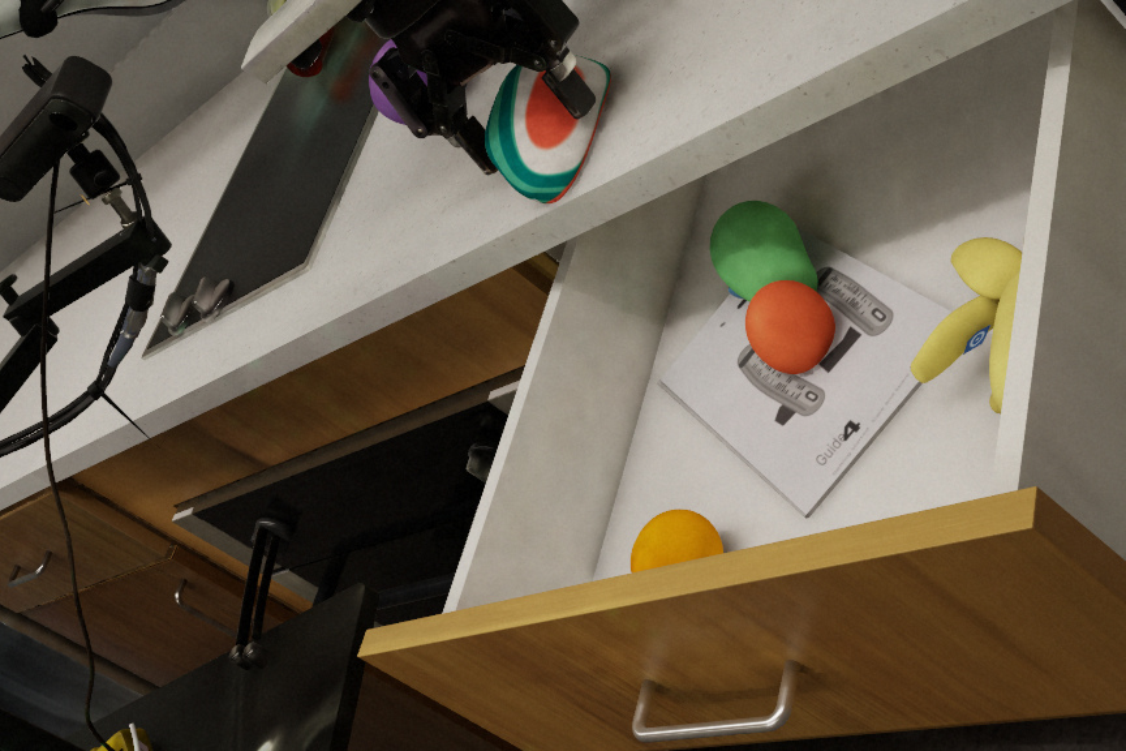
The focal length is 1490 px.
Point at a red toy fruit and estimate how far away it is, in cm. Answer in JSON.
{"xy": [787, 335], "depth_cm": 88.9}
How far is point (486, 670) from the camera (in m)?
0.851
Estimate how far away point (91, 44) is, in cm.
197.8
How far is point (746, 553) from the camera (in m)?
0.671
